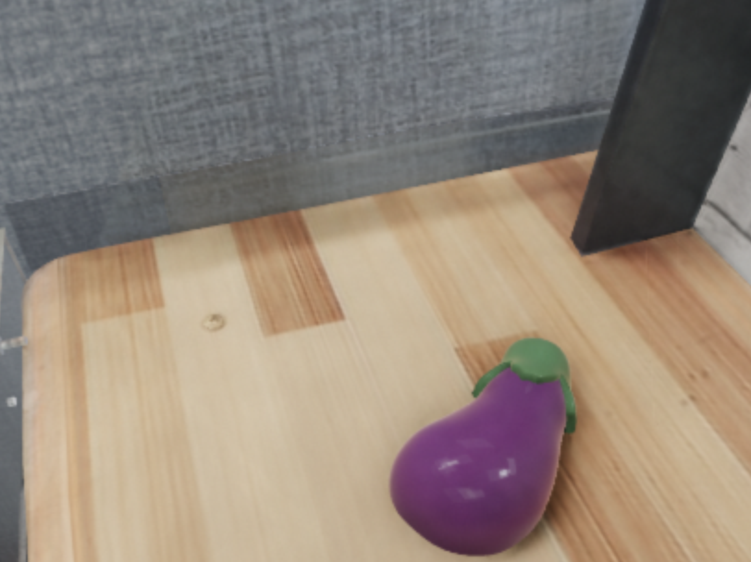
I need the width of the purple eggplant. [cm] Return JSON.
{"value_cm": 3.5}
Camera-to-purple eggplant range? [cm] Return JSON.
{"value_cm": 19.3}
